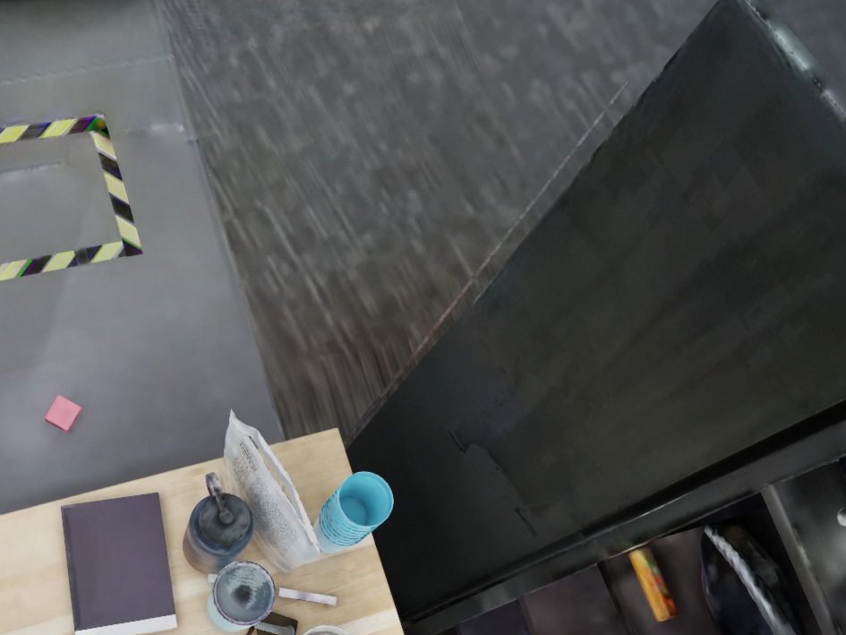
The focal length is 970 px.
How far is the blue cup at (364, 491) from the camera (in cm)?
136.1
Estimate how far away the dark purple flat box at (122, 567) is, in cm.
143.1
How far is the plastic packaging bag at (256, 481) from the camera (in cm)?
140.5
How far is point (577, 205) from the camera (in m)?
1.180
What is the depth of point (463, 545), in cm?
195.5
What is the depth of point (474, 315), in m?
1.503
